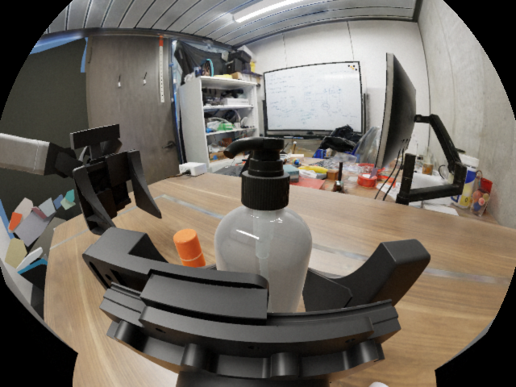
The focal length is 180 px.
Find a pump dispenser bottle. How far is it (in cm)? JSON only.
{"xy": [264, 226], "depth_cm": 10.4}
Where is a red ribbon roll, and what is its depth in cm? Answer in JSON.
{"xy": [368, 182], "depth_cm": 69.8}
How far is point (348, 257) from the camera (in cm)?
26.6
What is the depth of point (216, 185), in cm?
66.0
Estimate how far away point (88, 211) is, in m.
0.190
